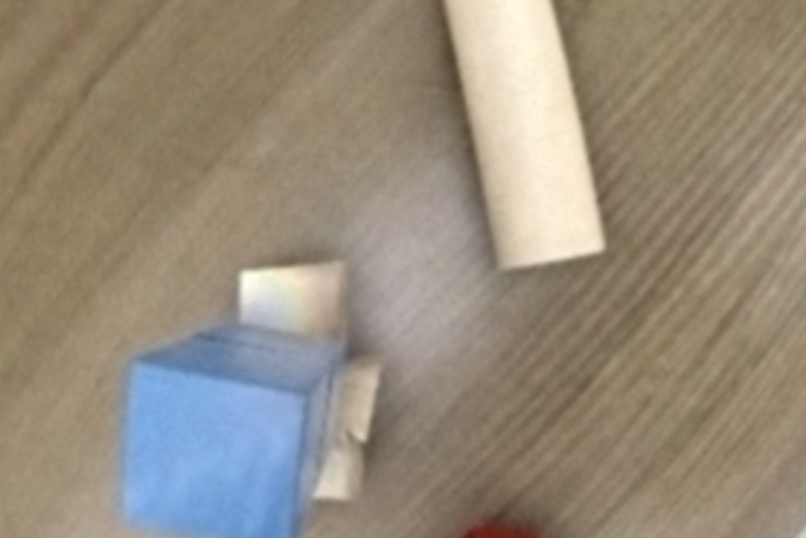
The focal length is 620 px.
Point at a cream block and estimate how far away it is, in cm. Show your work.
Pixel: (324, 295)
Opposite edges: (239, 302), (345, 302)
Apparent size = 345 − 239 = 106 px
Actual size ≈ 2.7 cm
Depth = focal length × actual size / apparent size = 620 × 2.7 / 106 = 15.8 cm
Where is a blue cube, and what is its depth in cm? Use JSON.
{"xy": [231, 449], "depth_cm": 9.2}
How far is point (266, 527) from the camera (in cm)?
9.3
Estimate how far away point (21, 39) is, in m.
0.175
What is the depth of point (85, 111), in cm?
17.8
